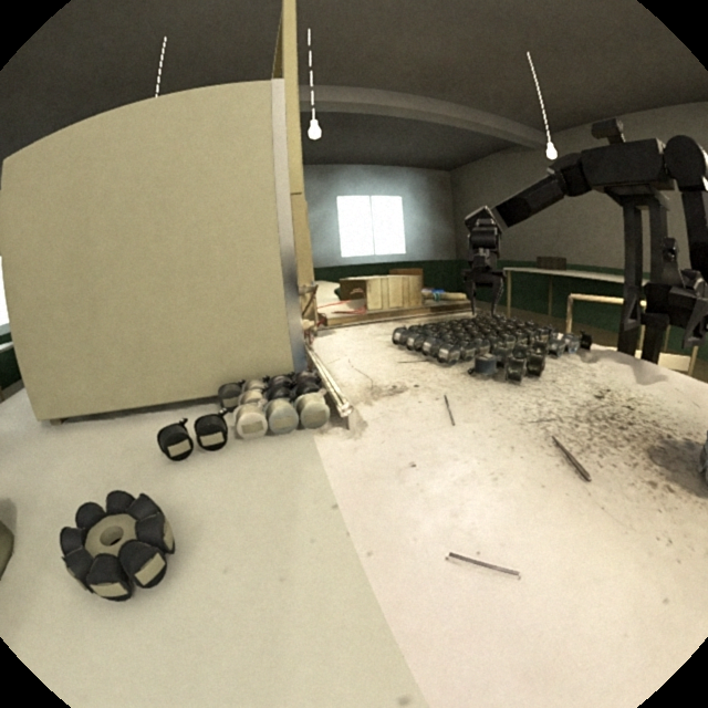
Depth ordering question: the black beige wheel at <115, 568> in front of the coil at <179, 448> relative to the camera? -> Yes.
How far does the black beige wheel at <115, 568> sit from pixel <85, 204> (centimeters)? No need to be exact. -> 40 cm.
Where along the depth axis is pixel <231, 293>, counting from the camera (centimeters)? No need to be exact. -> 35 cm.
Pixel <229, 170> is how far from the camera (centimeters)? No need to be exact. -> 30 cm.
